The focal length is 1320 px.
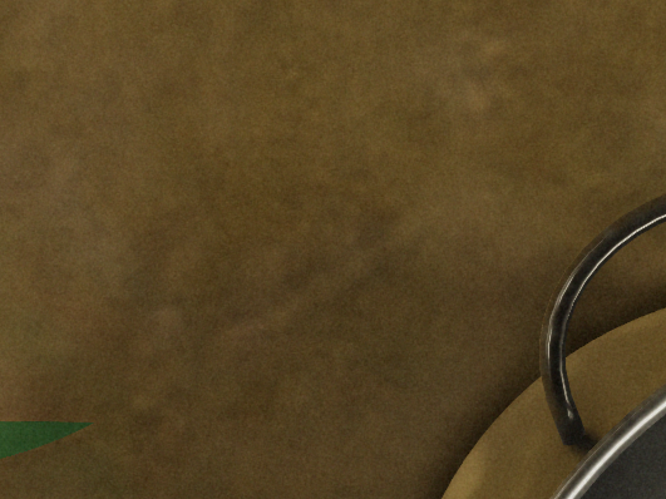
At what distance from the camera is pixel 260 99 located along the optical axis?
199 mm

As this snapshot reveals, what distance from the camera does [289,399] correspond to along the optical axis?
20.2 centimetres

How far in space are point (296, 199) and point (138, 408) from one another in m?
0.04

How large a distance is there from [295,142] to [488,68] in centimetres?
3.2

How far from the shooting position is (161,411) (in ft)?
0.65

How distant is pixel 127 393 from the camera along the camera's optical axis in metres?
0.20

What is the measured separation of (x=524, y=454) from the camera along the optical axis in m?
0.18

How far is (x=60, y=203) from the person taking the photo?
19.5cm

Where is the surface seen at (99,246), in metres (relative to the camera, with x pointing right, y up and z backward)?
(-0.035, 0.001, -0.196)

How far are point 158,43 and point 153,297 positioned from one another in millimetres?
38

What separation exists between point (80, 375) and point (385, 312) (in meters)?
0.05

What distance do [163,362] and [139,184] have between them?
0.03 m

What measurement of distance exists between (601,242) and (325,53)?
57 mm

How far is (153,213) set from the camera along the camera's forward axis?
0.20 meters

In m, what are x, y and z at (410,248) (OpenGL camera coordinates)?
(0.012, 0.000, -0.204)

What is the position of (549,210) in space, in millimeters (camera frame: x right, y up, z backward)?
(33, 6, -207)

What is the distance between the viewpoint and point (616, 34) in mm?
208

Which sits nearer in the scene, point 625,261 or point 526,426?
point 526,426

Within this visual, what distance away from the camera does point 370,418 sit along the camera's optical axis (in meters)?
0.20
